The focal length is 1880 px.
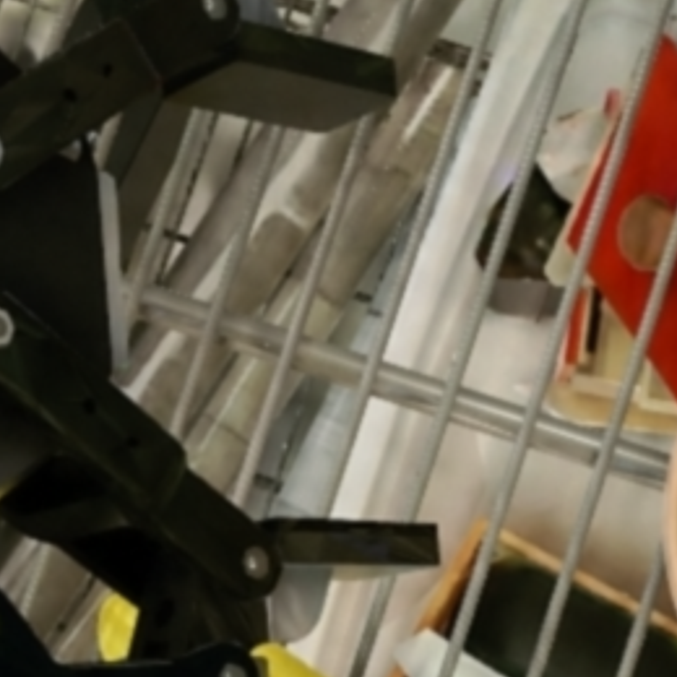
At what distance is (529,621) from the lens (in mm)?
800

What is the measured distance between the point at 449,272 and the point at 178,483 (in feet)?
1.973

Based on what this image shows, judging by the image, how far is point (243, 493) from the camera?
0.450m

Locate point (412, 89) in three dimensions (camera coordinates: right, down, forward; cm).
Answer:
(4.0, -13.3, 102.3)

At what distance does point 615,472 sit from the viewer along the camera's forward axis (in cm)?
47.2

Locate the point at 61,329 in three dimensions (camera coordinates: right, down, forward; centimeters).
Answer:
(-4.1, -0.1, 27.7)

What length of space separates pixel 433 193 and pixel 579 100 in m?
0.454

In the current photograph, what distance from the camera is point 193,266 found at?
100.7cm

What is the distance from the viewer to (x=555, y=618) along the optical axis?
1.446 feet

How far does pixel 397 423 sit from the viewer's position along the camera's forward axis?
34.10 inches

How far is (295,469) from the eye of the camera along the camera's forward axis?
99.9 centimetres

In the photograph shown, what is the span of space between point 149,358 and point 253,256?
7.7 centimetres

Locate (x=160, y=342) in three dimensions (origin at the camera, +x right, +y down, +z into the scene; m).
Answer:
(-0.094, 0.002, 0.999)

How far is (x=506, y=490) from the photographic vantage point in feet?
1.465

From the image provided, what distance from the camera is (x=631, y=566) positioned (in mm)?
859

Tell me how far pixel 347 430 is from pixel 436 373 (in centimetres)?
42.3
